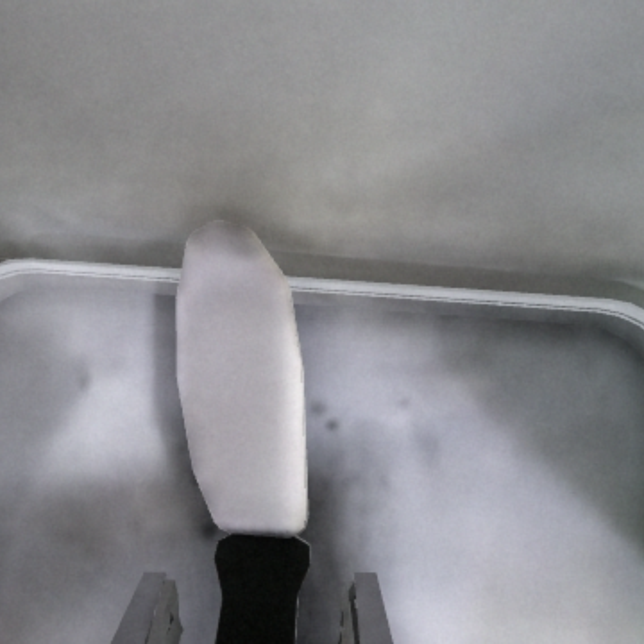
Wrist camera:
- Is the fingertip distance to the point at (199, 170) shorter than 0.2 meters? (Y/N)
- Y
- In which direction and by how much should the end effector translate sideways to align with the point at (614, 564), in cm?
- 7.8 centimeters to the right
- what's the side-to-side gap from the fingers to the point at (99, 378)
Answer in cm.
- 4.2 centimeters to the left
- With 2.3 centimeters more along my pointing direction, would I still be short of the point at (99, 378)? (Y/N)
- Y
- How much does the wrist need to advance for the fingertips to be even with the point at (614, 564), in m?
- 0.018 meters
